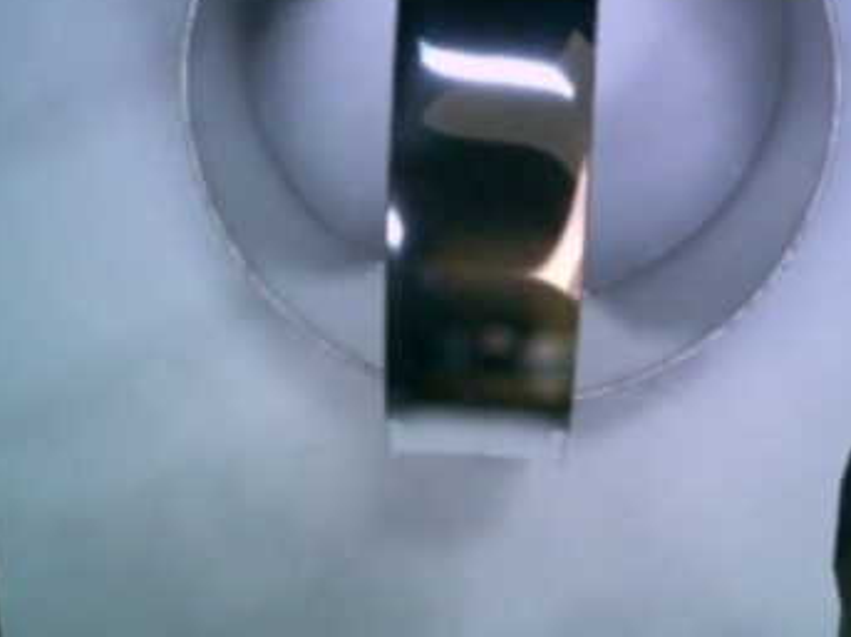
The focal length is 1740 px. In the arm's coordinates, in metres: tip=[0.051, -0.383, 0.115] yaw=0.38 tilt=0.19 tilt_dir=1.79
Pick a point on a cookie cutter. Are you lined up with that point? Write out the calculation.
Cookie cutter: pixel (470, 50)
Spot straight below the gripper: (446, 327)
Offset right in the image ~ 0.001 m
Offset up in the image ~ 0.020 m
Image right, in the arm's axes = (cos(yaw), sin(yaw)) = (cos(0.38), sin(0.38)) = (0.929, 0.371)
Image up, in the arm's axes = (-sin(yaw), cos(yaw)) = (-0.371, 0.929)
Move = offset right * image right + offset up * image up = 0.001 * (0.929, 0.371) + 0.020 * (-0.371, 0.929) = (-0.006, 0.019) m
Target = tip + move = (0.051, -0.383) + (-0.006, 0.019) = (0.045, -0.364) m
Length of the move = sqrt((-0.006)**2 + 0.019**2) = 0.01992 m
Lined up (within 0.02 m)? 0.01992 < 0.02, so yes
